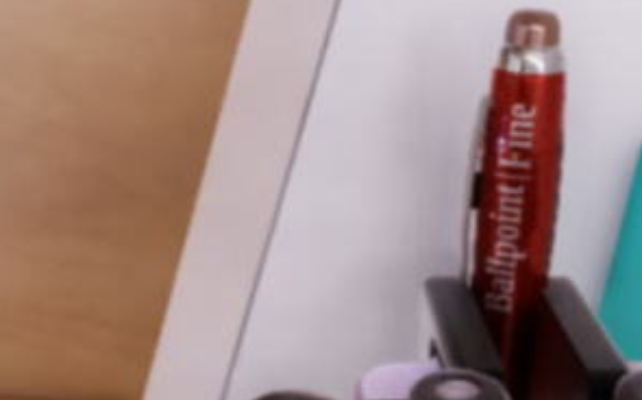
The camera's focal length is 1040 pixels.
Looking at the red pen located at (525, 175) and the surface at (51, 85), what sits nearer the lens is the red pen located at (525, 175).
When the surface at (251, 246) and the surface at (490, 190) are compared by camera distance, the farther is the surface at (251, 246).
Out of the surface at (621, 129) and the surface at (29, 148), the one further from the camera is the surface at (29, 148).
The nearer to the camera, of the surface at (146, 198) and the surface at (479, 353), is the surface at (479, 353).
The surface at (146, 198) and the red pen located at (525, 175) are 7.9 inches apart.
As the crow flies, the surface at (490, 190) to the surface at (51, 85) is 7.5 inches.
